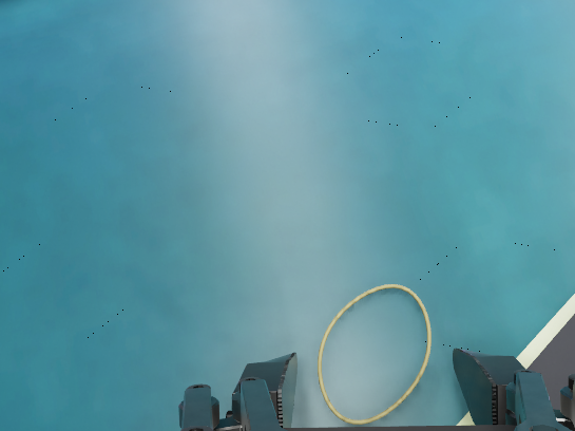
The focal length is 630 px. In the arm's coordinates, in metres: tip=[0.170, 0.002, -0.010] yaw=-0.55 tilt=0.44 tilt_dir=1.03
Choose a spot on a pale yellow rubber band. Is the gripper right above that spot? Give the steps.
Pale yellow rubber band: pixel (428, 343)
Where the gripper would land: (374, 361)
Gap right in the picture ≈ 0.020 m
Gap up in the picture ≈ 0.005 m
Picture right, in the arm's axes = (cos(yaw), sin(yaw)) = (cos(-0.55), sin(-0.55)) = (0.853, -0.523)
Picture up, in the arm's axes = (-sin(yaw), cos(yaw)) = (0.523, 0.853)
Move = gap right * picture right + gap up * picture up = 0.020 * (0.853, -0.523) + 0.005 * (0.523, 0.853) = (0.020, -0.006) m
Target = tip + move = (0.170, 0.002) + (0.020, -0.006) = (0.190, -0.004) m
Distance to move = sqrt(0.020^2 + (-0.006)^2) = 0.021 m
Lined up (within 0.02 m)? 0.021 >= 0.02, so no
